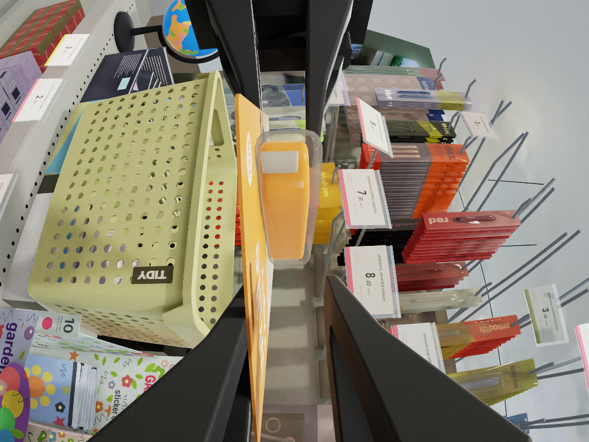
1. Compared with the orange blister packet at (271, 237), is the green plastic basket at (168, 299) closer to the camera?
no
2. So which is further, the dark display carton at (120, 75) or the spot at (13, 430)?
the dark display carton at (120, 75)
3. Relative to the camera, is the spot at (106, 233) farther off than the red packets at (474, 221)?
no
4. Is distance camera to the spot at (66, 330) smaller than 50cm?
yes
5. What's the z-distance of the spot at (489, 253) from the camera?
about 54.2cm
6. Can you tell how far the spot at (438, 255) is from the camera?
about 54.1cm
